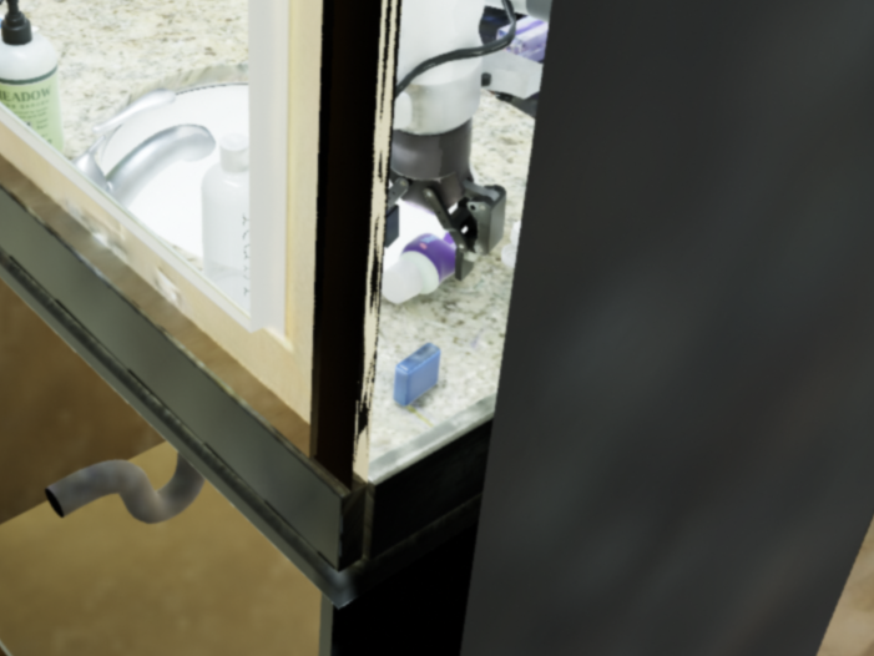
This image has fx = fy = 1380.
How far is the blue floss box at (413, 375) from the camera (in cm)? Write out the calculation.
Real size ≈ 4.8 cm
Edge pixels: (392, 392), (439, 356)
Apparent size = √((439 - 392)² + (392 - 356)²) = 59 px
Distance from the camera = focal length · real size / apparent size = 1380 · 4.8 / 59 = 112.3 cm
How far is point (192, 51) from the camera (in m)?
1.556
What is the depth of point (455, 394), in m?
1.137
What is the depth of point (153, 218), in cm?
152.6
